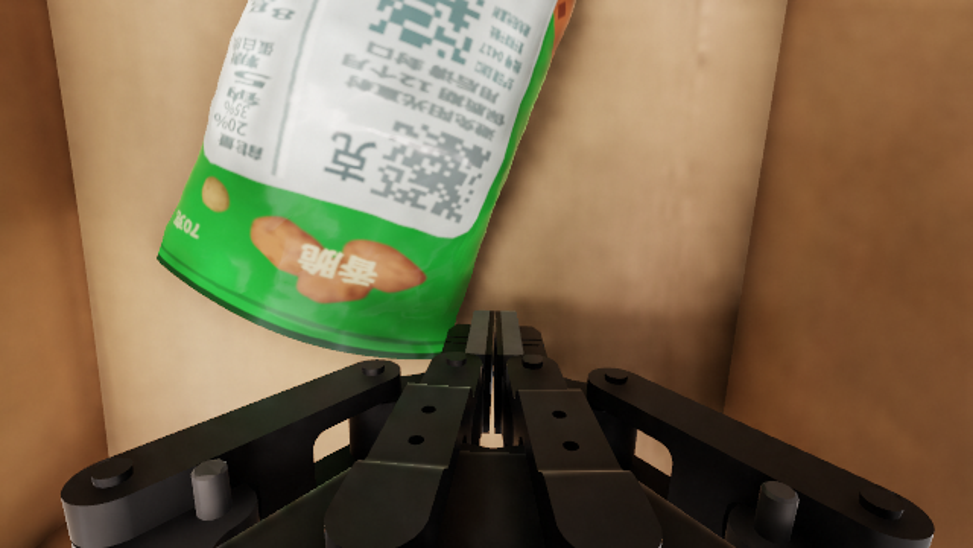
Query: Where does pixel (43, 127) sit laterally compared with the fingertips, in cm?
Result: left 15.0
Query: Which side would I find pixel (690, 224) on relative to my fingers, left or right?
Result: right
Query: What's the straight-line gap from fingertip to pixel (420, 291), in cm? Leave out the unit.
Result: 3.0
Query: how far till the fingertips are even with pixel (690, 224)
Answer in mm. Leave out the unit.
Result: 31
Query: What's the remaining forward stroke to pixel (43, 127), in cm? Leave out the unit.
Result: 2.5
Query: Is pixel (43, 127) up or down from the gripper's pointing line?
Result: up
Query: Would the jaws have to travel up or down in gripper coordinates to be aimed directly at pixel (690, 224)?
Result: up
